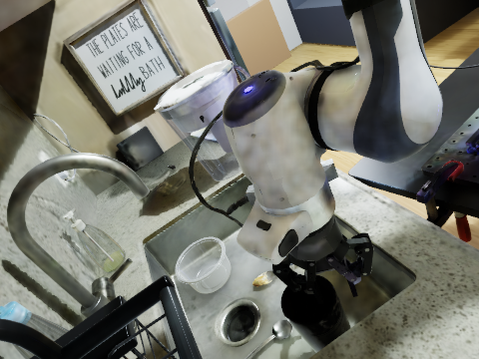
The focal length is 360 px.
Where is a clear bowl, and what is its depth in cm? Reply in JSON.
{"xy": [209, 265], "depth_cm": 96.2}
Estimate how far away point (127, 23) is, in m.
1.124
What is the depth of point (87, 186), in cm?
127.5
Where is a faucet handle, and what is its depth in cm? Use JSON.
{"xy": [125, 265], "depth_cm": 73.6}
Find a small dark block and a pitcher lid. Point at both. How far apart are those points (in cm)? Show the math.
Small dark block: pixel (145, 143), depth ≈ 128.3 cm
Pitcher lid: pixel (210, 73), depth ≈ 85.0 cm
Offset across the image ≈ 27.4 cm
Depth offset = 128.3 − 85.0 = 43.3 cm
Total distance = √(offset across the image² + depth offset²) = √(27.4² + 43.3²) = 51.2 cm
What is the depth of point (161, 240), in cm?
94.9
